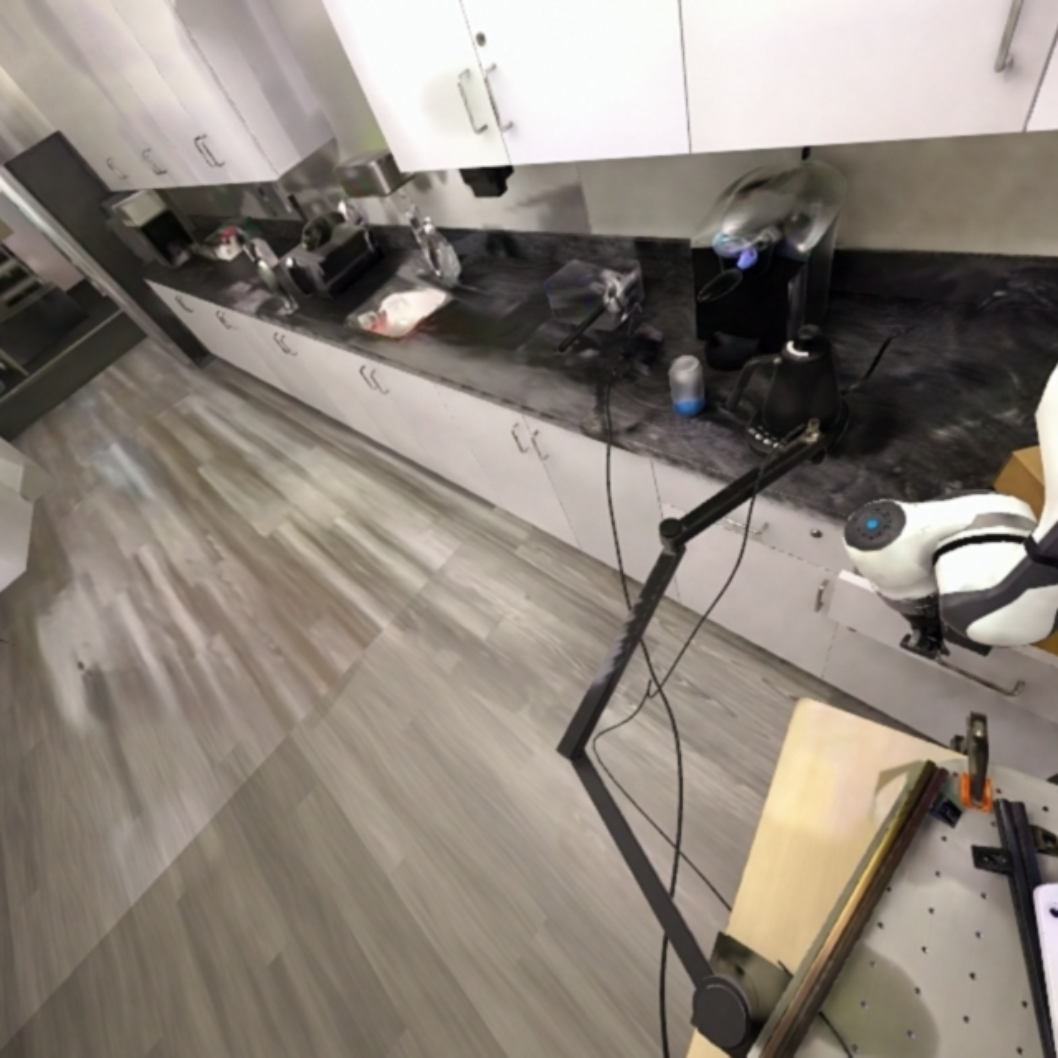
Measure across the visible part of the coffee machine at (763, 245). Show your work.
Actual span ≈ 28.1 cm
Edge pixels: (692, 234), (832, 257)
Span in the image = √((832 - 692)² + (257 - 234)²) = 142 px
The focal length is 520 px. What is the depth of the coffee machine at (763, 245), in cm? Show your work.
Distance = focal length · actual span / span in the image = 520 · 28.1 / 142 = 102.9 cm
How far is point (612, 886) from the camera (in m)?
1.435
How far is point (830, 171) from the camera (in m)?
1.014
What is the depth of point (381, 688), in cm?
207.6
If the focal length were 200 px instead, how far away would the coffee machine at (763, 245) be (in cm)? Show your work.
Distance = focal length · actual span / span in the image = 200 · 28.1 / 142 = 39.6 cm
